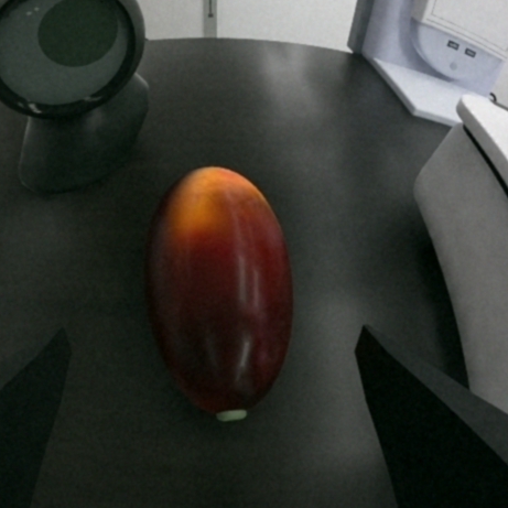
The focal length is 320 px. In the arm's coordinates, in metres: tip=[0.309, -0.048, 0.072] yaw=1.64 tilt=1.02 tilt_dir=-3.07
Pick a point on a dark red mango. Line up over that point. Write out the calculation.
Dark red mango: pixel (212, 288)
Spot straight below the gripper: (213, 368)
Offset right in the picture ~ 0.000 m
Offset up in the picture ~ 0.026 m
Picture right, in the arm's axes = (cos(yaw), sin(yaw)) = (cos(1.64), sin(1.64)) = (-0.069, 0.998)
Picture up, in the arm's axes = (-sin(yaw), cos(yaw)) = (-0.998, -0.069)
Move = offset right * picture right + offset up * picture up = 0.000 * (-0.069, 0.998) + 0.026 * (-0.998, -0.069) = (-0.026, -0.002) m
New position = tip + move = (0.309, -0.048) + (-0.026, -0.002) = (0.283, -0.050) m
Distance to move = sqrt((-0.026)**2 + (-0.002)**2) = 0.026 m
Lined up to begin with (within 0.02 m)? 0.026 >= 0.02, so no
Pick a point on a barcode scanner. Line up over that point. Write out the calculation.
Barcode scanner: pixel (96, 24)
Spot straight below the gripper: (213, 368)
Offset right in the picture ~ -0.060 m
Offset up in the picture ~ 0.156 m
Picture right, in the arm's axes = (cos(yaw), sin(yaw)) = (cos(1.64), sin(1.64)) = (-0.069, 0.998)
Picture up, in the arm's axes = (-sin(yaw), cos(yaw)) = (-0.998, -0.069)
Move = offset right * picture right + offset up * picture up = -0.060 * (-0.069, 0.998) + 0.156 * (-0.998, -0.069) = (-0.152, -0.071) m
New position = tip + move = (0.309, -0.048) + (-0.152, -0.071) = (0.157, -0.119) m
Distance to move = sqrt((-0.152)**2 + (-0.071)**2) = 0.168 m
Lined up to begin with (within 0.02 m)? 0.168 >= 0.02, so no
